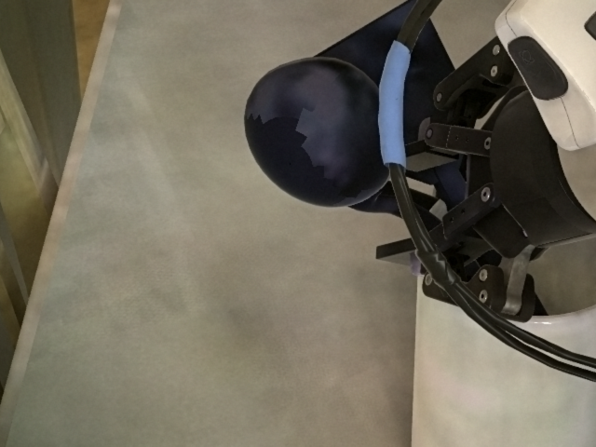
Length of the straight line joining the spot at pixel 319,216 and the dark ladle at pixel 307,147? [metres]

approx. 0.39 m

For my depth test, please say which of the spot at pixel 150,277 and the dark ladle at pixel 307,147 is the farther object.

the spot at pixel 150,277

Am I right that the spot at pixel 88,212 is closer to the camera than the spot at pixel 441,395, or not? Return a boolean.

false

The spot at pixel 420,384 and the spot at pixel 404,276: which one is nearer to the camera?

the spot at pixel 420,384

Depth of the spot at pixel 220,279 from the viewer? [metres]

approx. 1.40 m

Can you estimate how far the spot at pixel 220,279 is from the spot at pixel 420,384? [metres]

approx. 0.24 m

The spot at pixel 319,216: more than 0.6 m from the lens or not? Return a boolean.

true

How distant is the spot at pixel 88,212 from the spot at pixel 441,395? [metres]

approx. 0.36 m

